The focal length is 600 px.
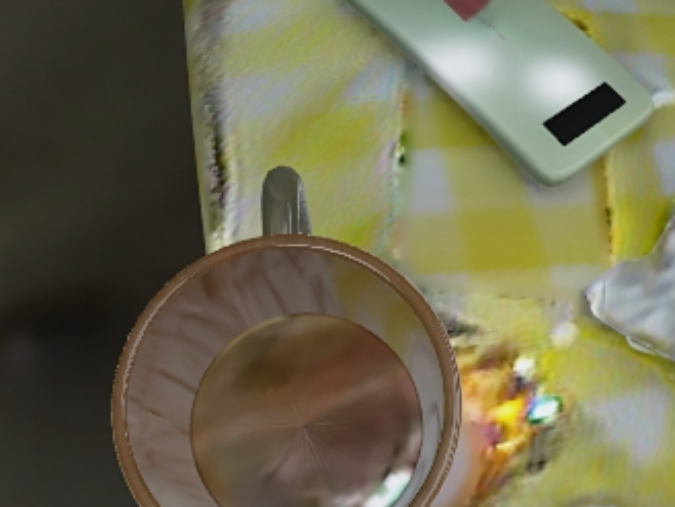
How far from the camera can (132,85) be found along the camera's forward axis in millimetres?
1232

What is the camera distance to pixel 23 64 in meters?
1.30

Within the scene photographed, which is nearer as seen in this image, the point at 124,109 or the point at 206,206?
the point at 206,206

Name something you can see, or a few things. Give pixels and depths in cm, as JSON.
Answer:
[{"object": "brown mug", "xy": [335, 397], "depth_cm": 16.7}, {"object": "phone", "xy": [538, 101], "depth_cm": 24.7}]

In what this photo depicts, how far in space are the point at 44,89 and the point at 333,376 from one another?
135.3 centimetres

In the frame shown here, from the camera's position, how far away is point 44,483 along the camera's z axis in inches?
35.71

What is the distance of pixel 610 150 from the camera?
24.9cm

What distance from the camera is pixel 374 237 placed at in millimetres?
238

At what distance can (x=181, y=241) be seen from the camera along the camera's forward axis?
1072 mm

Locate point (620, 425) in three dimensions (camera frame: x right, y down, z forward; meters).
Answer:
(0.108, 0.063, 0.203)

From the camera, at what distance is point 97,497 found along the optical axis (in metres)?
0.90

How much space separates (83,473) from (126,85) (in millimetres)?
815

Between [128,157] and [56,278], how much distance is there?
28.3 cm

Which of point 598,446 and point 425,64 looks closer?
point 598,446

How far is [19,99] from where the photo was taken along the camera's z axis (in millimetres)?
1253

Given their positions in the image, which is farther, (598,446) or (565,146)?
(565,146)

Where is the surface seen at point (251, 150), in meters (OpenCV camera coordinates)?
(-0.037, -0.045, 0.258)

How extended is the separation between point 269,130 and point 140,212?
90.9 cm
